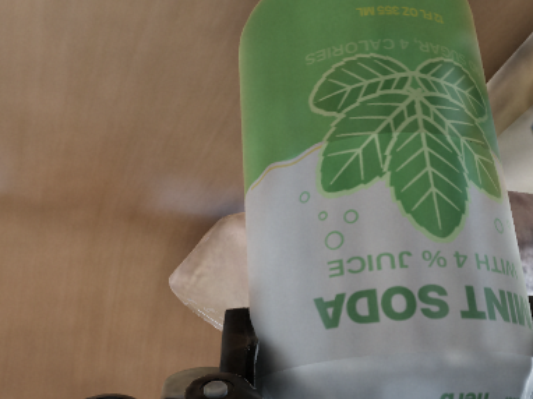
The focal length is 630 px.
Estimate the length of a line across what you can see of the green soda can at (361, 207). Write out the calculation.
Actual size: about 6.0 cm
Edges: (245, 217), (507, 196)
Apparent size = sqrt((507 - 245)^2 + (217 - 196)^2) = 263 px
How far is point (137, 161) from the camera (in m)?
0.269
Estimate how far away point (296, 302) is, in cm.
13.1
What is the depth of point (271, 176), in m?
0.145
